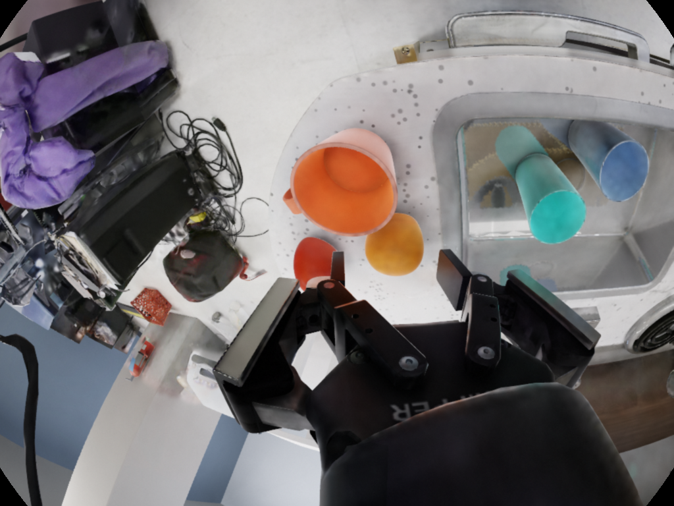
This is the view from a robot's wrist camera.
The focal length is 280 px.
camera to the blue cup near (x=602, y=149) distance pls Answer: Roughly 11.1 cm.
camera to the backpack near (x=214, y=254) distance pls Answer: Roughly 105.1 cm.
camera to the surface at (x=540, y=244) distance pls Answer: Roughly 23.0 cm.
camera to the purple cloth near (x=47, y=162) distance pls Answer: Roughly 37.1 cm.
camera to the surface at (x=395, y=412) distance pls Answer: Roughly 6.3 cm.
